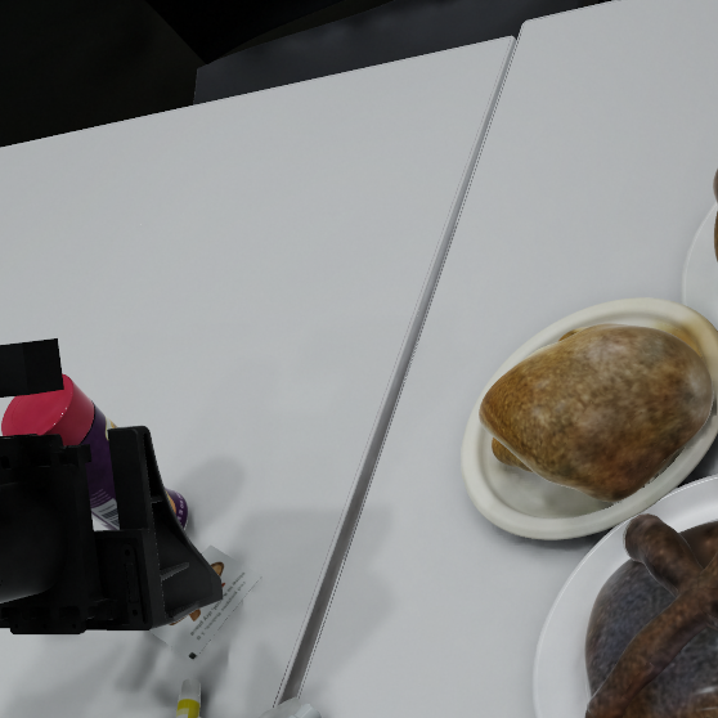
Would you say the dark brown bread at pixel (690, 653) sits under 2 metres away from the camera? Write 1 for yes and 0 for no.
1
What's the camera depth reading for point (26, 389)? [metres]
1.004
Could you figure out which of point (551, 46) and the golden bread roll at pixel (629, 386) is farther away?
point (551, 46)
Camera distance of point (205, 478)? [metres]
1.240
